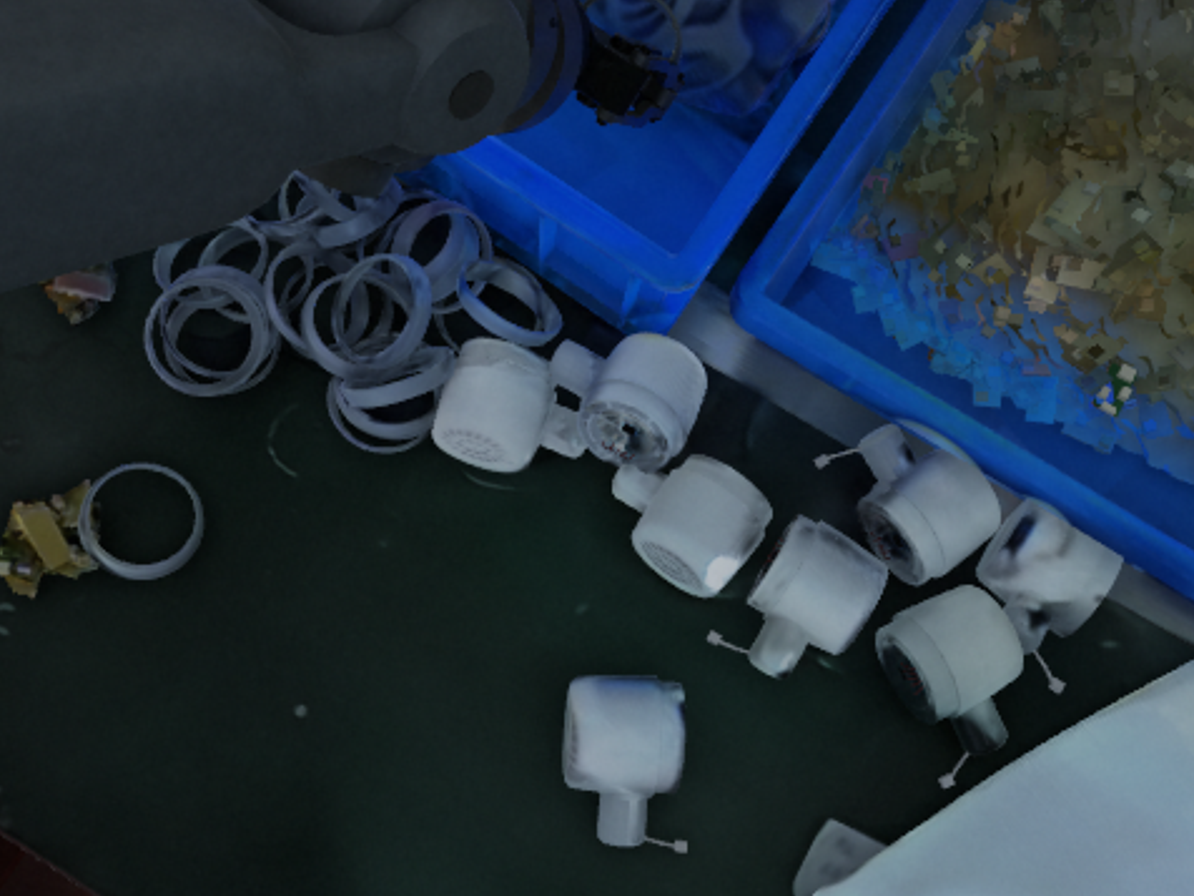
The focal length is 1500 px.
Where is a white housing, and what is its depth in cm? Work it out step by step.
Pixel: (495, 410)
Edges: (441, 389), (576, 428)
Apparent size = sqrt((576 - 441)**2 + (428 - 389)**2) = 141 px
Real size ~ 7.5 cm
Distance = focal length * real size / apparent size = 1500 * 7.5 / 141 = 79.8 cm
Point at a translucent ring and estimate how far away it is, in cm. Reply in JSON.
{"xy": [420, 289], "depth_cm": 77.4}
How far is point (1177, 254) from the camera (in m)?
0.85
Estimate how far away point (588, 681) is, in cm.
74.2
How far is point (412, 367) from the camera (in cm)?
81.8
